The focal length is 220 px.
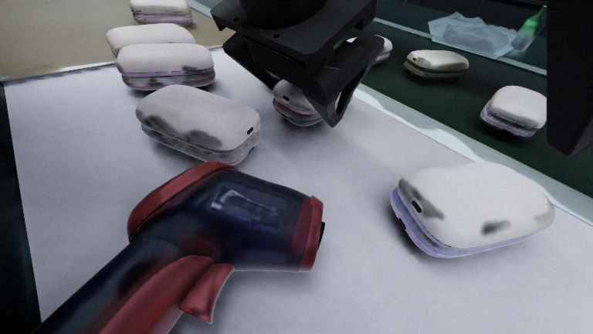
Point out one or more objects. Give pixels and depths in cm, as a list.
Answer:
- white rounded block [205, 132]: 15.4 cm

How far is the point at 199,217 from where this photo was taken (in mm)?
104

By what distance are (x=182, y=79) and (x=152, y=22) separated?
0.241 meters

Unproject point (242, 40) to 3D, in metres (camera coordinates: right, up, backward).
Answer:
(-0.045, 0.107, -0.188)

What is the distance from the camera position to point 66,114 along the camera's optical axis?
209mm

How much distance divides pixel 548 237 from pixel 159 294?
0.839 feet

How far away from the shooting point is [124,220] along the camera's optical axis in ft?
0.464

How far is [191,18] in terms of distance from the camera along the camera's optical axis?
0.405 meters

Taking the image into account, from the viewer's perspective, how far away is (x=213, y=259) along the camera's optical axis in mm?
103

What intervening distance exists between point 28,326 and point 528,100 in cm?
44.7

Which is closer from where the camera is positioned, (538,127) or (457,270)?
(457,270)

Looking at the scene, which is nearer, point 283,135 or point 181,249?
point 181,249

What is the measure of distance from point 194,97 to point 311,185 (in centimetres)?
11.6

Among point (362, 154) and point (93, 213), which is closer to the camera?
point (93, 213)

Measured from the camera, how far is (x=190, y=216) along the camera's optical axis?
0.340ft

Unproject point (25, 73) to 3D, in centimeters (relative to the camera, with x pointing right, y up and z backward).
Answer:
(-29.7, 10.2, -24.3)

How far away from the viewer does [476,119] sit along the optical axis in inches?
11.66

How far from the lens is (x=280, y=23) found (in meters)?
0.131
